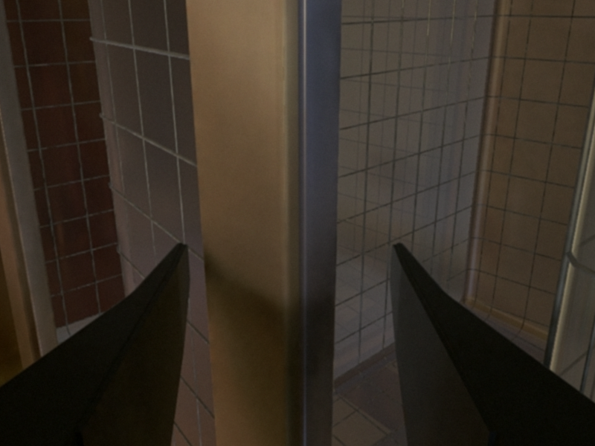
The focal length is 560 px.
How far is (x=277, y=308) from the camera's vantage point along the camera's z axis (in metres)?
0.131

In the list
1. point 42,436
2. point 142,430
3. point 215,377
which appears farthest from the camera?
point 215,377

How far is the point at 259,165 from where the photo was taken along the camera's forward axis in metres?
0.122

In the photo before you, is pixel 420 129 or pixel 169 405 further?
pixel 420 129

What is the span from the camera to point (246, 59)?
0.116 metres

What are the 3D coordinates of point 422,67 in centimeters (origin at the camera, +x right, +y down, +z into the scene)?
(9.5, -11.9, 42.8)

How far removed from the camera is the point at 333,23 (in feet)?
0.364

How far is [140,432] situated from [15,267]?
0.243m

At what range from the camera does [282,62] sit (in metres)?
0.108

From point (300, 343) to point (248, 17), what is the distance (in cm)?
7.5

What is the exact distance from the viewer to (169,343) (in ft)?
0.434

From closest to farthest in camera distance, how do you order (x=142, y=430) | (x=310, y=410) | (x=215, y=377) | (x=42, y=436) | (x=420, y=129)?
(x=42, y=436) < (x=142, y=430) < (x=310, y=410) < (x=215, y=377) < (x=420, y=129)

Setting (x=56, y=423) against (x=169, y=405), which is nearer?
(x=56, y=423)

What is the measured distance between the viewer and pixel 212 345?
16.0cm

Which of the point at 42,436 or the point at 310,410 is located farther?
the point at 310,410

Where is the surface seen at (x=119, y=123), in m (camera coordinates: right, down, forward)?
(-0.077, -0.043, 0.242)

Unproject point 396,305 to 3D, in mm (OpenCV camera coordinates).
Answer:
(25, 21, 145)

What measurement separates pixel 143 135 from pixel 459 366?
6.38 inches

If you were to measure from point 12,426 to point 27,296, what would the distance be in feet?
0.873

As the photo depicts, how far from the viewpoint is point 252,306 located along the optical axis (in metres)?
0.139

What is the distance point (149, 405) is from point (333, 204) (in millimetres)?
58

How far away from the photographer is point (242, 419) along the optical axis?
15.8cm

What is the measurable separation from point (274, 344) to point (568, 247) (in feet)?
0.226
